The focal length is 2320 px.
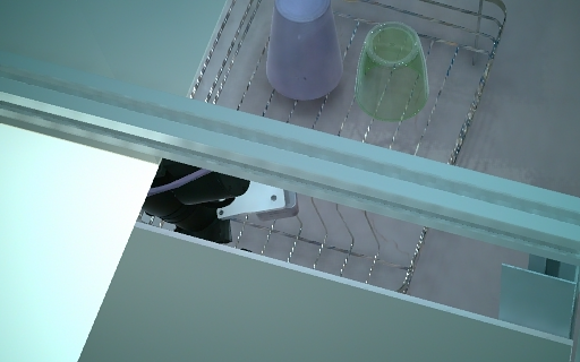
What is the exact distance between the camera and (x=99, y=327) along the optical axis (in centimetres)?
163.1

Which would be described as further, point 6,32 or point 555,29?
point 555,29

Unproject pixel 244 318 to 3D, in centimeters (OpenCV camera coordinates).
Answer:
(-3.1, 9.2, 154.5)

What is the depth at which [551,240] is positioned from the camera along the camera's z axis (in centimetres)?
136.6

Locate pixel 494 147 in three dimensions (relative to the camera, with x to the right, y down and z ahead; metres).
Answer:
(0.230, -0.038, 2.613)

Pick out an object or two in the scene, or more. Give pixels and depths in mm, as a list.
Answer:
- metal wire dish rack (463,132): 2522 mm
- short green cup (383,54): 2539 mm
- purple cup (300,57): 2559 mm

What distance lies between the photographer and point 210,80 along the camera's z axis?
267.4cm

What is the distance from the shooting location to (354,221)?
2.57 m

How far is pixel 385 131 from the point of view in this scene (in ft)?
8.62

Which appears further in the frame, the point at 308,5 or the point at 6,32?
the point at 308,5

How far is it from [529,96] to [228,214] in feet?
1.75

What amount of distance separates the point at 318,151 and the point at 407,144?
1219mm

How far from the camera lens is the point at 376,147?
1396 mm

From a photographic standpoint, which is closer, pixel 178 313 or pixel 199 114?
pixel 199 114

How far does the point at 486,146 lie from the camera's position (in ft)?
8.58

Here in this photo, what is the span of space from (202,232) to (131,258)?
0.75m

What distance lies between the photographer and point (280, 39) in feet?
8.37

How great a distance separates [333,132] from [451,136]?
13.3 cm
